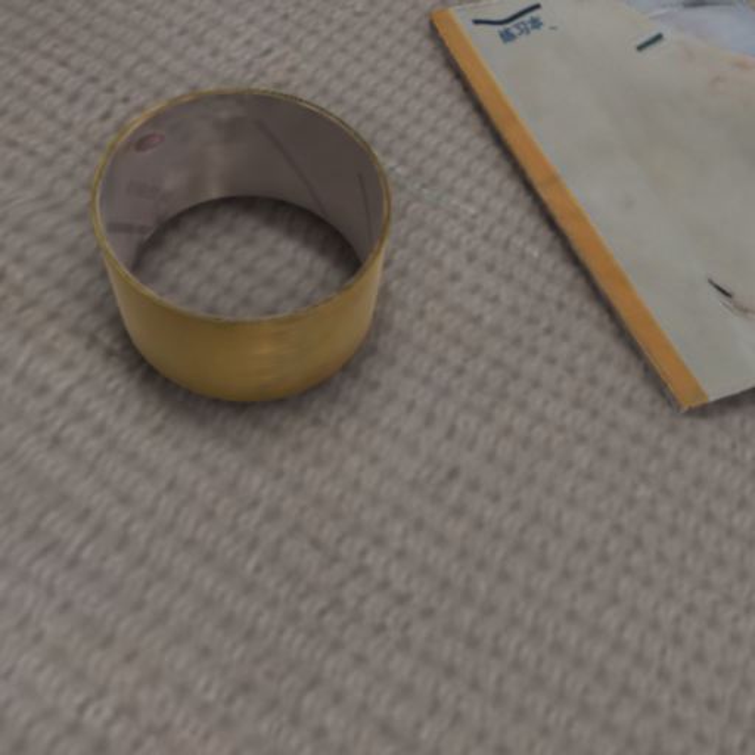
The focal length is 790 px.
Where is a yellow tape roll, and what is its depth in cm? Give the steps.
Location: (189, 157)
Edge pixels: (241, 88), (241, 400)
Size in the image = 400 - 88 = 312 px
Real size ≈ 10.2 cm
Distance from the camera = focal length * real size / size in the image = 790 * 10.2 / 312 = 25.8 cm
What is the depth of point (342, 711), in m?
0.227
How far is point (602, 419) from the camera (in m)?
0.278
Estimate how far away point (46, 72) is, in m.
0.318
